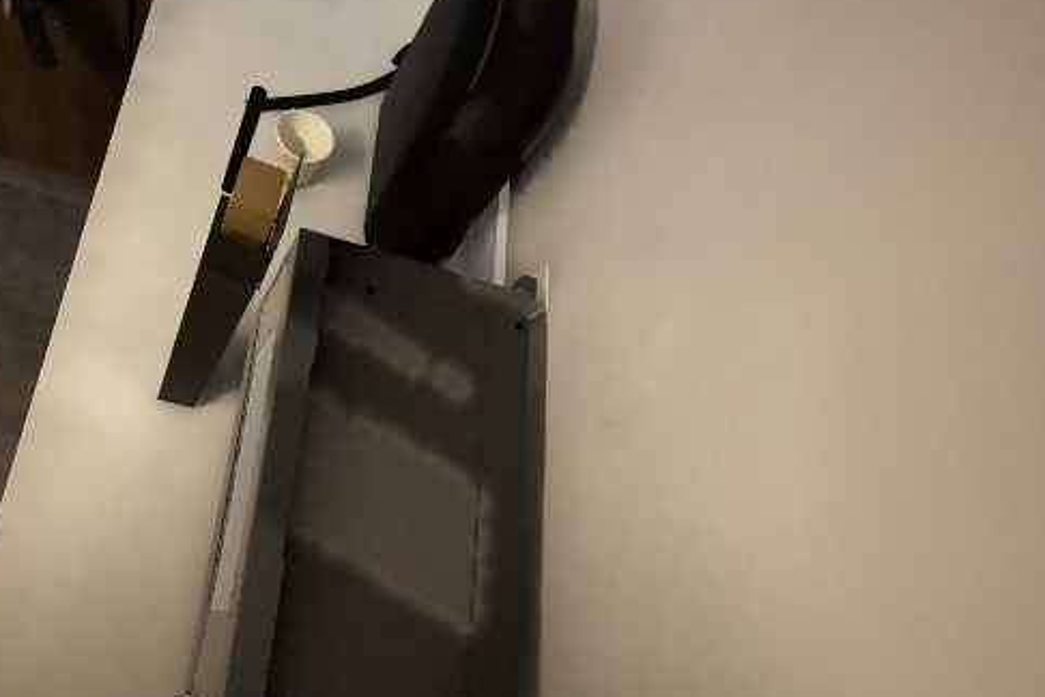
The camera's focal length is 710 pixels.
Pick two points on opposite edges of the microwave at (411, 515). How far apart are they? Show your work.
Actual span ~ 37.7 cm
Endpoints: (217, 510), (524, 519)
Apparent span = sqrt((524 - 217)**2 + (519 - 510)**2) = 307 px
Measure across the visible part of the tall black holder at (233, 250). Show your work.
Actual span ~ 5.5 cm
Endpoints: (206, 242), (270, 261)
Apparent span = sqrt((270 - 206)**2 + (261 - 242)**2) = 67 px
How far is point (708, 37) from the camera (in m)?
0.81
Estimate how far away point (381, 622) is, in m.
0.70
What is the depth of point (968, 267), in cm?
48.6
